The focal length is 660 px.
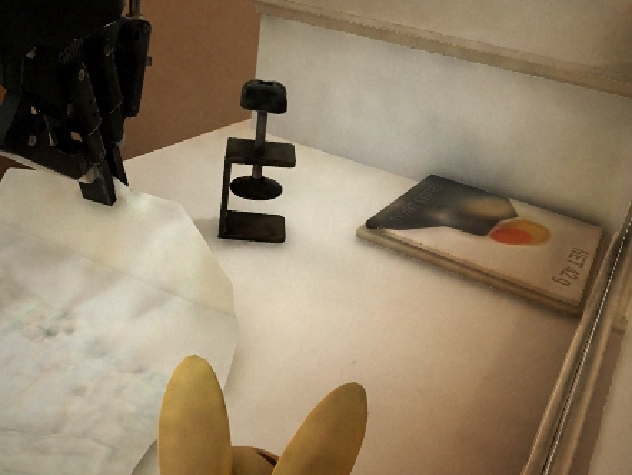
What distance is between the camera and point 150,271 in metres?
0.41

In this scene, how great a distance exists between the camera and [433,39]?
636 millimetres

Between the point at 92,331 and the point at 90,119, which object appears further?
the point at 92,331

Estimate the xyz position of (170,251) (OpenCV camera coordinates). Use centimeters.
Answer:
(-9.1, 0.9, 41.5)

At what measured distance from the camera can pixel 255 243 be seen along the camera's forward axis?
1.761 ft

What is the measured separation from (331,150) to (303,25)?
0.459 ft

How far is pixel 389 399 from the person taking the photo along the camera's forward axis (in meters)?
0.39

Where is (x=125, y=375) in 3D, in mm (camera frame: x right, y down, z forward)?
(-105, 76, 364)

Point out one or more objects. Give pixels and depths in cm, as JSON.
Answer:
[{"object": "black clamp", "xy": [263, 153], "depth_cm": 51.8}, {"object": "yellow bunny toy", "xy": [329, 445], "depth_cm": 18.5}]

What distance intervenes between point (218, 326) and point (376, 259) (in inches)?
7.44

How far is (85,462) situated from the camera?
0.30 m

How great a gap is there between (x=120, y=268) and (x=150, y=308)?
3.7 cm

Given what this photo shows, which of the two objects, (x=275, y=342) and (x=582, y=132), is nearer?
(x=275, y=342)

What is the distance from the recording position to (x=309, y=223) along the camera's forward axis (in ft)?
1.91

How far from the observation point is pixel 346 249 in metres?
0.55

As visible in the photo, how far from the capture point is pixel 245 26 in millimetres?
2041

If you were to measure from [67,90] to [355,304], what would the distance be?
0.788ft

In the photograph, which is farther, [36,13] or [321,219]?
[321,219]
